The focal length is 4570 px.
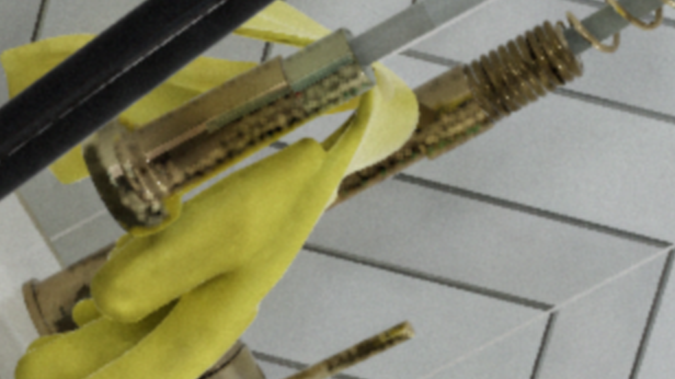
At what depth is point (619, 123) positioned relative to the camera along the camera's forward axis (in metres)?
2.14

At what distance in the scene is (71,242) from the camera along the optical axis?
7.064 ft

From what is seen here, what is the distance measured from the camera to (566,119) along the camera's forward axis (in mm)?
2136

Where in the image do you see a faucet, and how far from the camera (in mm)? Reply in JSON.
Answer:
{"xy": [283, 95], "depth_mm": 1829}

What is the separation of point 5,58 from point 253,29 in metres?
0.11

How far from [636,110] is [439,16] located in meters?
0.33

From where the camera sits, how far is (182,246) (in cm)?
187.6

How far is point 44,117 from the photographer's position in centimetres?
116.3

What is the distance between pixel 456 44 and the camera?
83.58 inches

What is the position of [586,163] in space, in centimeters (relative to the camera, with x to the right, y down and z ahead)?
(11.6, -1.2, 214.3)

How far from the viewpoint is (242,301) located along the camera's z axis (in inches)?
74.10

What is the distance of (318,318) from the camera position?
216.8 centimetres

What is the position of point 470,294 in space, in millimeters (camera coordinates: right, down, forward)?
(63, 50, 2164)

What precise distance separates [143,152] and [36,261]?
0.28m

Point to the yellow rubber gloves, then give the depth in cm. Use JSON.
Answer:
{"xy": [207, 261], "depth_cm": 188.0}
